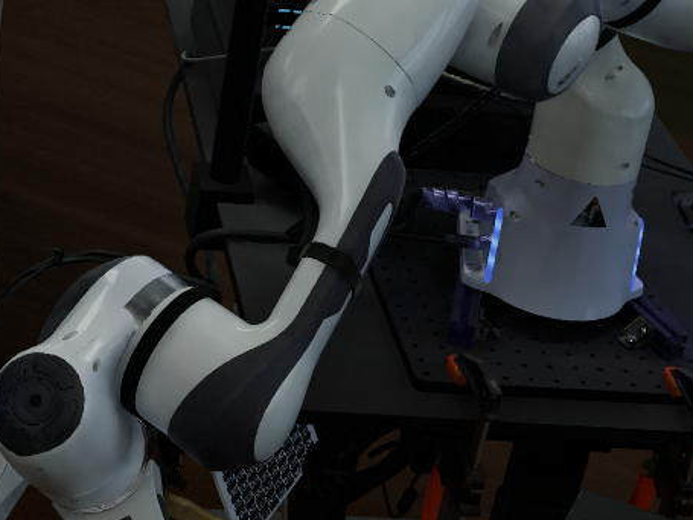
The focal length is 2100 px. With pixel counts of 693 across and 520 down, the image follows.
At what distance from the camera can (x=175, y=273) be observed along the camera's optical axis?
1495 millimetres

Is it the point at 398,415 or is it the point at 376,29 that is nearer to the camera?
the point at 376,29

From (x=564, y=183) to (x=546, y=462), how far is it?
277 millimetres

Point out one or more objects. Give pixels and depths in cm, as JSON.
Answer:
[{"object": "foosball rod", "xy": [185, 517], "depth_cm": 169.9}, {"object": "clamp", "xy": [460, 470], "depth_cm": 192.0}]

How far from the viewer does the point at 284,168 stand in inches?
86.91

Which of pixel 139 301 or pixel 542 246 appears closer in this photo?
pixel 139 301

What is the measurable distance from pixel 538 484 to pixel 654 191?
1.660ft

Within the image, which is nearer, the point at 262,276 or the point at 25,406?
the point at 25,406

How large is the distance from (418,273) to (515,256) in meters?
0.132

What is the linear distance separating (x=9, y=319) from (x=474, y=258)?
5.233 ft

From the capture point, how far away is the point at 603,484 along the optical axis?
3412mm

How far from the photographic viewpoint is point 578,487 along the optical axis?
206.8 cm

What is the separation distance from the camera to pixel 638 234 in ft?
6.752

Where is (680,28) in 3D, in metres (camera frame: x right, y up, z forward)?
(0.295, 0.205, 1.864)

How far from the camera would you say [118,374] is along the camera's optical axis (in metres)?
1.455

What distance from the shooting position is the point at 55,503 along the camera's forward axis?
5.013 ft

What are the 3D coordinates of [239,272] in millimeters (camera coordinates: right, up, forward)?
(-106, -12, 2085)

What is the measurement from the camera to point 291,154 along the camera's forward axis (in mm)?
1515
